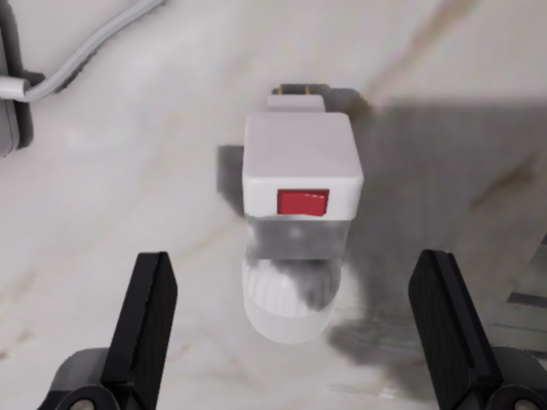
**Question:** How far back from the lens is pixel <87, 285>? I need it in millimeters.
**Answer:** It's roughly 247 mm from the lens.

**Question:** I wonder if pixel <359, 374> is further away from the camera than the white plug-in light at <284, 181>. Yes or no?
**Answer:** Yes.

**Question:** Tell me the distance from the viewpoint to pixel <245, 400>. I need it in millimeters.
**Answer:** 298 mm or so.

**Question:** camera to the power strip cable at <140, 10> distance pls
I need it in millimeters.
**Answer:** Roughly 172 mm from the viewpoint.

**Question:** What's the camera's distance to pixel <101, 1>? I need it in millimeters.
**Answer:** 176 mm.

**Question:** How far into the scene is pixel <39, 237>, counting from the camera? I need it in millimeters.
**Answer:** 231 mm or so.

